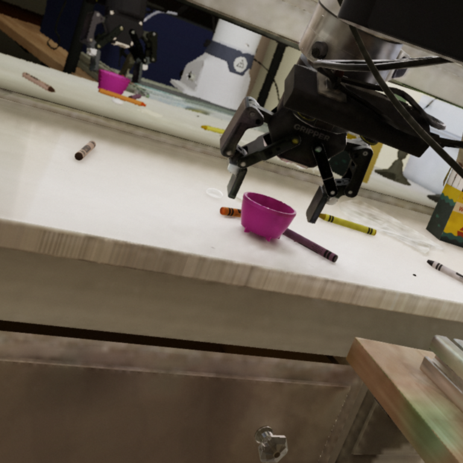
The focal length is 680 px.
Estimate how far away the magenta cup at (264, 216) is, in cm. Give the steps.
Actual span ≈ 5.3 cm
Edges: (241, 207), (288, 226)
Span in the image = √((288 - 241)² + (226 - 207)²) = 51 px
Depth = focal length × actual span / span in the image = 680 × 5.3 / 51 = 70.7 cm
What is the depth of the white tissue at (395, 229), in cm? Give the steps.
Actual span ≈ 15.9 cm
Edges: (340, 202), (429, 247)
Span in the image = √((429 - 340)² + (247 - 202)²) = 100 px
Depth = focal length × actual span / span in the image = 680 × 15.9 / 100 = 108.1 cm
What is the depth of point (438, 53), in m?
0.292
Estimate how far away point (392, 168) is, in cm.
123.7
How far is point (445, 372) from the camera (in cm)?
62.9
